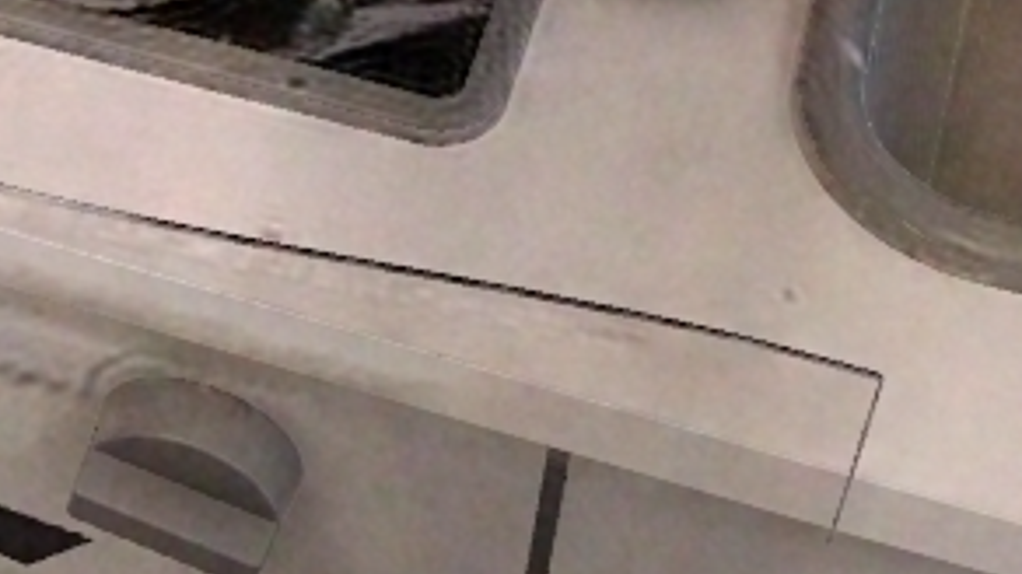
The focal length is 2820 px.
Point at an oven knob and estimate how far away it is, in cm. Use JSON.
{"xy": [166, 495], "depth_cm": 53.1}
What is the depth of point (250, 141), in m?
0.52
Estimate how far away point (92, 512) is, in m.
0.53
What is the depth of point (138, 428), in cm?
52.6
